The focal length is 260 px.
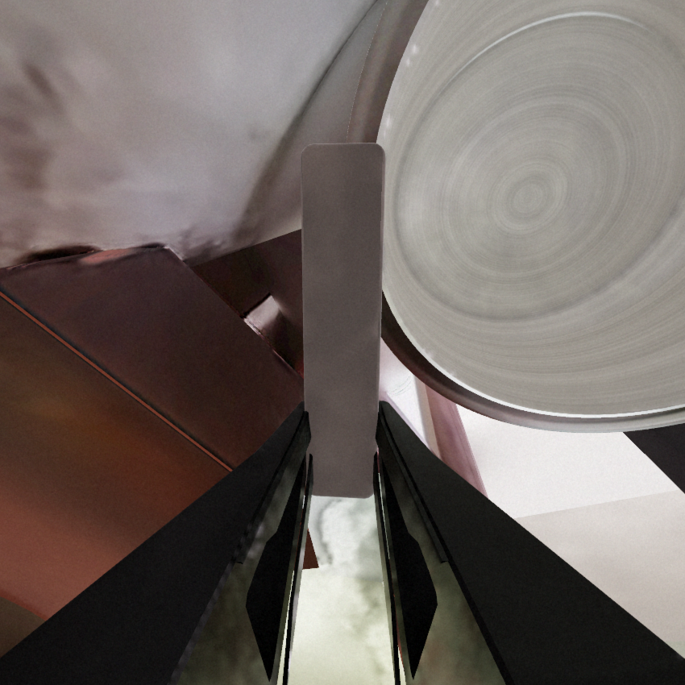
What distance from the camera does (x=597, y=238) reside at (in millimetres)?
318

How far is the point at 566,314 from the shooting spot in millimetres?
365

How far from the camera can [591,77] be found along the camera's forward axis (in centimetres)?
24.1

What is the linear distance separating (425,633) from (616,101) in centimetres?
47.5

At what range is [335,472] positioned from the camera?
0.301ft

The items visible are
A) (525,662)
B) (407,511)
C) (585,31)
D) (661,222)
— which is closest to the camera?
(525,662)

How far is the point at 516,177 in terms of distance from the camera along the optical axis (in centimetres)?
29.8

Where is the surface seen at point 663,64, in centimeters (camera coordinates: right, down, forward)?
(33.6, -29.3, 22.8)

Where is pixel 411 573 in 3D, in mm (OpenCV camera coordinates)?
(18, 57, 72)

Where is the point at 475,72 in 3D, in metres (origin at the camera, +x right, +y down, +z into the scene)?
(0.150, -0.309, 0.253)

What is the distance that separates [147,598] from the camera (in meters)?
0.04

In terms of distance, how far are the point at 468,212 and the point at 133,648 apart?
0.41m

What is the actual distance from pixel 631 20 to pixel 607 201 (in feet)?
0.56

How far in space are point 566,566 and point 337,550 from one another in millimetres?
90

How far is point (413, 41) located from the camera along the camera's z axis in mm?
135

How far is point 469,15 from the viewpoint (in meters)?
0.19

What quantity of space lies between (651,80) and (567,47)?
0.317ft

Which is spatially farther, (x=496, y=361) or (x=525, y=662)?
(x=496, y=361)

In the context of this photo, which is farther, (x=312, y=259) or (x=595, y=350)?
(x=595, y=350)

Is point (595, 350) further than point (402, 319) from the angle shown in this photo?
Yes

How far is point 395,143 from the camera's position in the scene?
278 mm

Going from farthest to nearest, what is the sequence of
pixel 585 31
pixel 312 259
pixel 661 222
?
1. pixel 661 222
2. pixel 585 31
3. pixel 312 259

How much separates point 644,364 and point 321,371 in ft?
1.24
